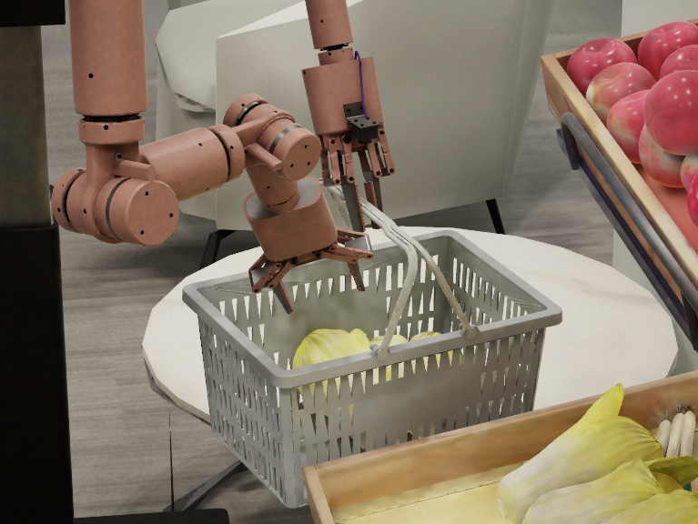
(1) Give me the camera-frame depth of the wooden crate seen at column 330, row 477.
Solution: I'd estimate 3.14 m.
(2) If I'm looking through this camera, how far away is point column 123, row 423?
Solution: Roughly 4.68 m from the viewpoint.
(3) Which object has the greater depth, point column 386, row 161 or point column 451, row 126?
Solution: It would be point column 451, row 126.
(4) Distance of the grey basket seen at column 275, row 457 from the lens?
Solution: 3.24 m from the camera.
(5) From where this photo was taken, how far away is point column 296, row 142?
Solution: Point column 296, row 142 sits about 2.88 m away.
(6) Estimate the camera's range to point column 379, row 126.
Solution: Point column 379, row 126 sits about 3.28 m away.
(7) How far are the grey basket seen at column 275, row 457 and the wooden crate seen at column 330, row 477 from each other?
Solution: The distance is about 0.12 m.
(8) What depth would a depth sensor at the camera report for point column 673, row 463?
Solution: About 2.94 m.
